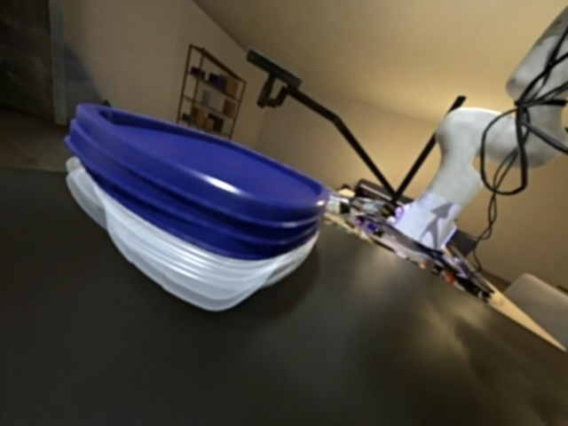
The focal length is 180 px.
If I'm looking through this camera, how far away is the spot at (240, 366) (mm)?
Approx. 107 mm.

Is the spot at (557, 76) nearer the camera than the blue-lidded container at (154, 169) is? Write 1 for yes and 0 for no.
0

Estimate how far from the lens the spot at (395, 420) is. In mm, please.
Approx. 114 mm.

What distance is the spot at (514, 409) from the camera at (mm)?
Approx. 157 mm.

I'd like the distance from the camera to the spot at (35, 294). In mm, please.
Approx. 100 mm.

